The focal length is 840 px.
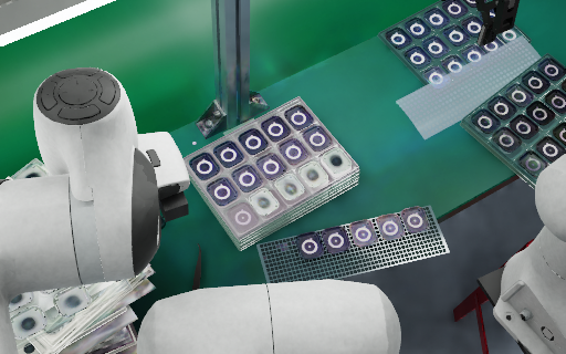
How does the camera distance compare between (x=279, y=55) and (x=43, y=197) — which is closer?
(x=43, y=197)

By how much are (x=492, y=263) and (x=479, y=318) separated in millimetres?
270

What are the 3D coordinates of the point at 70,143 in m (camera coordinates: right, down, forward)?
(-0.172, -0.027, 0.679)

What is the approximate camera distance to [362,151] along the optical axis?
52.95 inches

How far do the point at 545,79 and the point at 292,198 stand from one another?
0.501 meters

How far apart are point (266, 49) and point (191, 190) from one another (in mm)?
313

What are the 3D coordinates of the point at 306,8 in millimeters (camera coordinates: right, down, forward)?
(43, -303, 1508)

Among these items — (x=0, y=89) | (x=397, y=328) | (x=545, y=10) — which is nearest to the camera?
(x=397, y=328)

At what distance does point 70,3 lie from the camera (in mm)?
614

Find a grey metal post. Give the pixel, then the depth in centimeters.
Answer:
(220,112), 132.8 centimeters

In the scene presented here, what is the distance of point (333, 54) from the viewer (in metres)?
1.454

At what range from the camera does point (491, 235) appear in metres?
2.099

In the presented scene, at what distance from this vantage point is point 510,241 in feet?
6.861

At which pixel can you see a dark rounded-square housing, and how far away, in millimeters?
(312, 241), 1251 millimeters

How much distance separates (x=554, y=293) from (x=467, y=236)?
3.247ft

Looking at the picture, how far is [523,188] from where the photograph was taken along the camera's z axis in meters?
2.174

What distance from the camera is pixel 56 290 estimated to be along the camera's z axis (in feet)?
3.322

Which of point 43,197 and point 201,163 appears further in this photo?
point 201,163

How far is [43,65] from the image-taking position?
1417 mm
